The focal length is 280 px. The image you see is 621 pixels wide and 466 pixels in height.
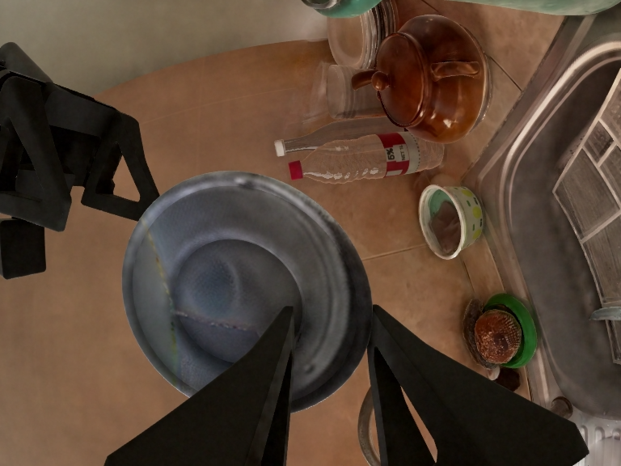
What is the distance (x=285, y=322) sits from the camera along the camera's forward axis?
0.077m

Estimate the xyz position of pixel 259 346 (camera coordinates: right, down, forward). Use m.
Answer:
(-0.012, 0.027, 0.061)

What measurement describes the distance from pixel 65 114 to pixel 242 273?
13.9 centimetres

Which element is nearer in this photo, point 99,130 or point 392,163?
point 99,130

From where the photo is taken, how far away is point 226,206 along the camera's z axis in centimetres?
9.2

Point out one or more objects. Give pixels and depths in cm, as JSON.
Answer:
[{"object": "clear bottle", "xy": [344, 168], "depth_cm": 44.6}, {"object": "white tub", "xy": [472, 233], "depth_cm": 39.5}, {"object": "brown cookware", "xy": [393, 86], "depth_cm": 34.5}, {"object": "round reddish-brown dome", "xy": [494, 323], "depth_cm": 34.1}, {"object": "brown ceramic pot", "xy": [448, 53], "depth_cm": 26.6}]

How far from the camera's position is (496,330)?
1.097 feet

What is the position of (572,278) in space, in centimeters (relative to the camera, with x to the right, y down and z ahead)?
(43.7, 7.6, 31.4)

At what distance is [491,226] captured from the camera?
0.386m

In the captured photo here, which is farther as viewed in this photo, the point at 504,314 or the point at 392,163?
the point at 392,163

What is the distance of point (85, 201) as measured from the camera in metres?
0.144

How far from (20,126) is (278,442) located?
5.99 inches

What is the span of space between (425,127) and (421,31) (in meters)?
0.140

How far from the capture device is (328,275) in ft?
0.296

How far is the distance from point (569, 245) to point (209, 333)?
530 mm

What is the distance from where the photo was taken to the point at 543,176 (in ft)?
1.109

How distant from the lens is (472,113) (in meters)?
0.296
